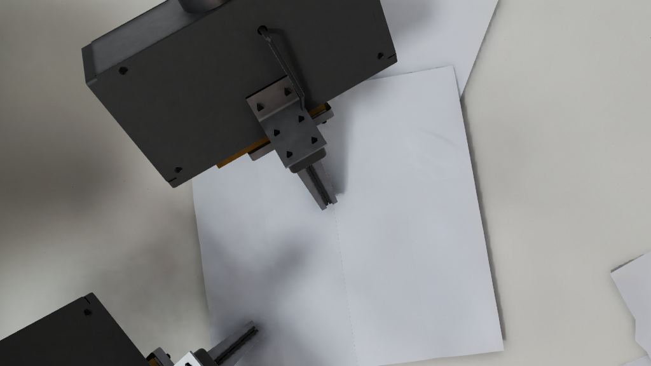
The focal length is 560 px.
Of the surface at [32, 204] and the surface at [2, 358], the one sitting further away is the surface at [32, 204].
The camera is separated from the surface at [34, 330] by 288 millimeters.
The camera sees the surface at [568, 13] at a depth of 436 millimeters.
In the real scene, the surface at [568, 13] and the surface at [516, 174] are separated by 136 millimeters, point to point.
